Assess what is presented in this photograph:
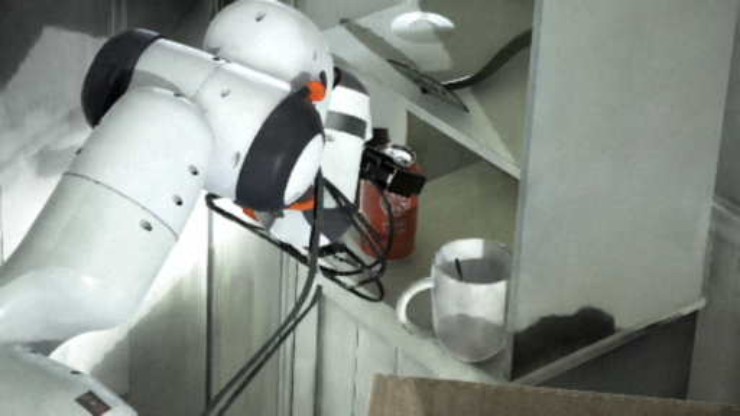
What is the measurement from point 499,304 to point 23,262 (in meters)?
0.751

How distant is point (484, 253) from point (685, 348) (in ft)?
0.983

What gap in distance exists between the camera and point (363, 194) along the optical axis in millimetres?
3020

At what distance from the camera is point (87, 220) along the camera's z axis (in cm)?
221.3

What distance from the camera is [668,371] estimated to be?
3057mm

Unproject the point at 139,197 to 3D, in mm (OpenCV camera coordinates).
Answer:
(-187, -9, 2223)

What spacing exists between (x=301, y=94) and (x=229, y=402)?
291 mm

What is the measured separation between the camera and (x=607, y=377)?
2984 mm

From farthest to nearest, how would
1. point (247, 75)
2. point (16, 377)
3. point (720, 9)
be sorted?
point (720, 9) > point (247, 75) > point (16, 377)

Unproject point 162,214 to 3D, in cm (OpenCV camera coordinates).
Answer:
(-17.0, 0.5, 223.5)

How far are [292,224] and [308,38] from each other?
31.5cm

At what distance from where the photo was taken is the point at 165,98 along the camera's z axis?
2257mm

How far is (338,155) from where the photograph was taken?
106.93 inches

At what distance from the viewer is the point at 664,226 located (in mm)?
2928

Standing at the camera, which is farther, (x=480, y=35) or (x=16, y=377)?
(x=480, y=35)

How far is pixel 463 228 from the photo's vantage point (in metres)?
3.124

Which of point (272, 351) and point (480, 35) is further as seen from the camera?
point (480, 35)
